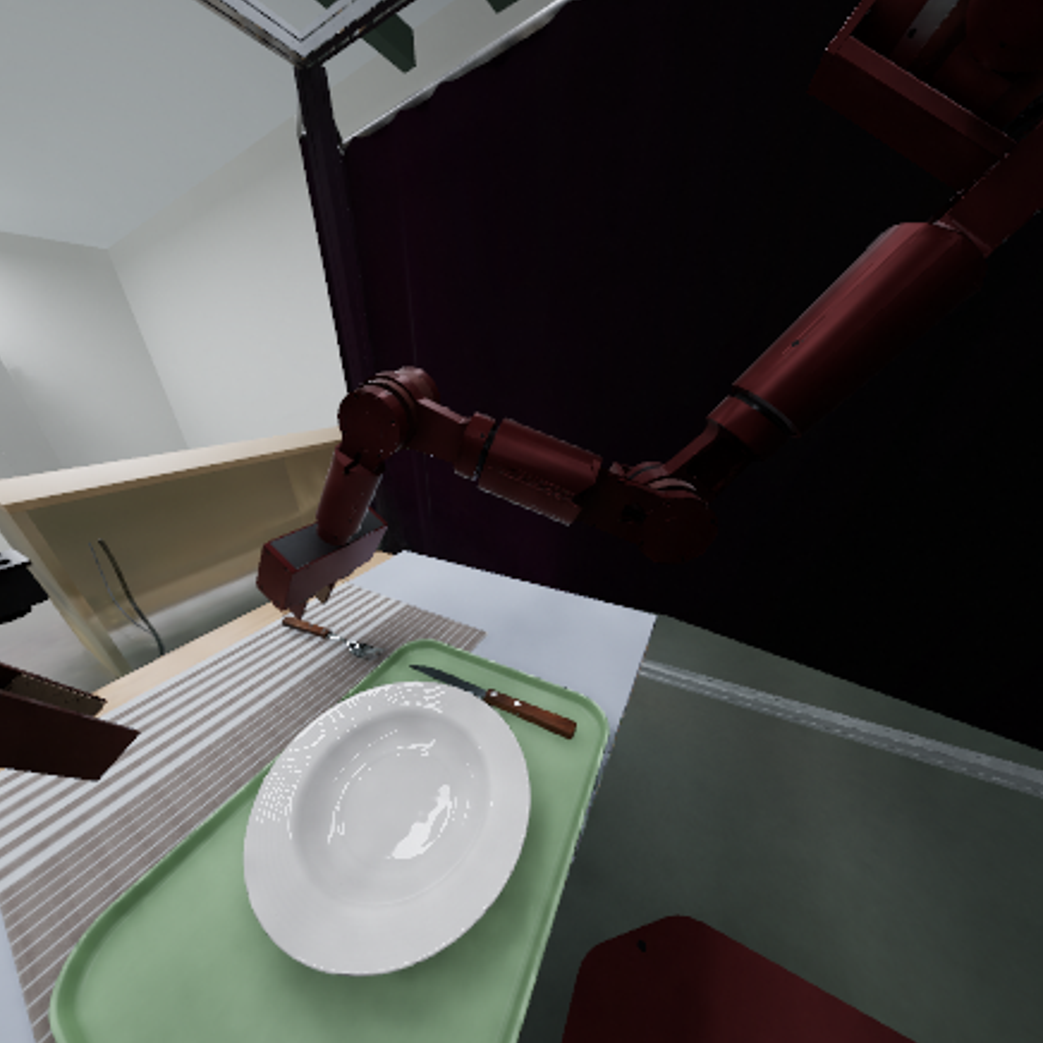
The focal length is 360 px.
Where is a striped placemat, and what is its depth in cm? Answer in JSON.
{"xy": [285, 673], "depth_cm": 46.5}
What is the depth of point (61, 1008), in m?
0.21
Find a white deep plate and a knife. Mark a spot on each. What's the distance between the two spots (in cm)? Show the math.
White deep plate: pixel (374, 826), depth ≈ 29.0 cm
Knife: pixel (549, 718), depth ≈ 36.6 cm
Difference across the image ≈ 16.6 cm
Depth difference = 36.6 - 29.0 = 7.6 cm
Straight-line distance = √(difference across the image² + depth difference²) = √(16.6² + 7.6²) = 18.3 cm
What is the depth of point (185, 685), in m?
0.46
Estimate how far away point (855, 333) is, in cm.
26.0
